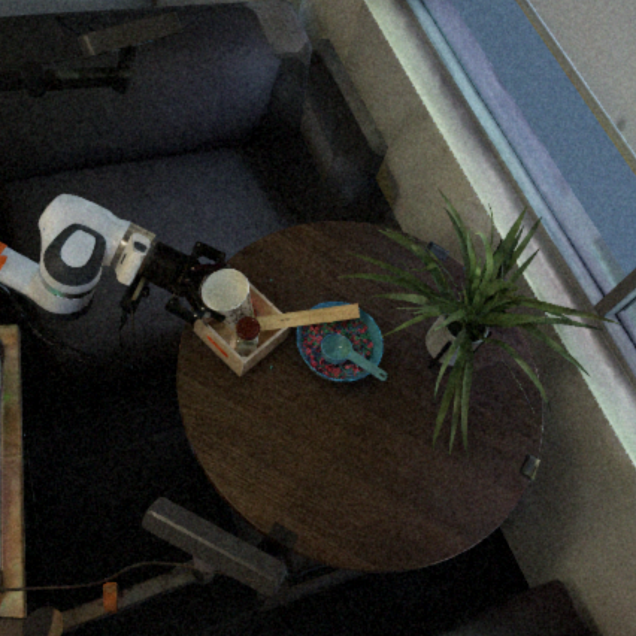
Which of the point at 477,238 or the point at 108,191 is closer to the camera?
the point at 477,238

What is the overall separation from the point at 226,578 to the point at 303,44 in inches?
66.27

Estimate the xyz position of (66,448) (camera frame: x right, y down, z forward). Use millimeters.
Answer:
(-791, 414, 2270)

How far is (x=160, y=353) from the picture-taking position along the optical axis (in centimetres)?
225.8

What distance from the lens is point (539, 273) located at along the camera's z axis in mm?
1924

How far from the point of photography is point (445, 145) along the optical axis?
209.8 centimetres

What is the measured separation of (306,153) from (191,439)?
1477 millimetres

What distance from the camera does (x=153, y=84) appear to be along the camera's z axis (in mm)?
2177

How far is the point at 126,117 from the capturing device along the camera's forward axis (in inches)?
87.69

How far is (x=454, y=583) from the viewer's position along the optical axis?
230.0cm

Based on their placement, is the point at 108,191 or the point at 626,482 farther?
the point at 108,191

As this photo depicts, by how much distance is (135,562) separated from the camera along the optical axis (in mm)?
2147

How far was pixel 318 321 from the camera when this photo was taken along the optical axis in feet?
4.498

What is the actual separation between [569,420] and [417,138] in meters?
0.973

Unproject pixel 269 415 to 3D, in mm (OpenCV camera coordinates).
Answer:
(-91, 186, 1349)

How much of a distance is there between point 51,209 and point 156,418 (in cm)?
127.5

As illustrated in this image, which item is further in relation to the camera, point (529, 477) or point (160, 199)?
point (160, 199)
